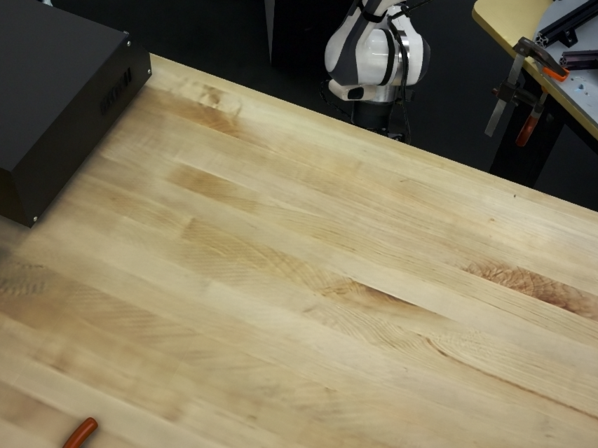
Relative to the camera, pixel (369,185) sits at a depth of 126.5 centimetres.
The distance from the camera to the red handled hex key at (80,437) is 98.8 centimetres.
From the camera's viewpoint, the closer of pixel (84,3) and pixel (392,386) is pixel (392,386).
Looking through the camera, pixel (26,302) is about 110.6 centimetres away.
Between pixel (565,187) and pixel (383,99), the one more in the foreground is pixel (383,99).
